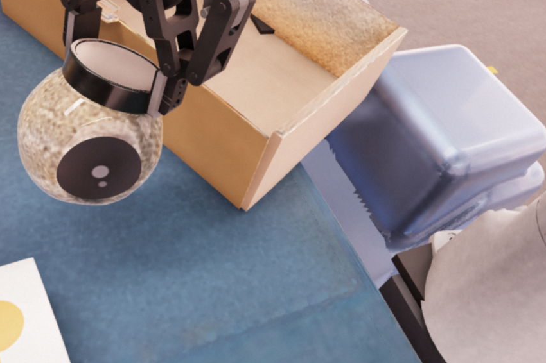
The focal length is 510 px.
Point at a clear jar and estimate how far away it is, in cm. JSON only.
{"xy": [99, 148], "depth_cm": 31.3}
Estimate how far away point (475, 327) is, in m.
0.409
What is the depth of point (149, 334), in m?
0.381
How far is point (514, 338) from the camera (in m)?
0.386
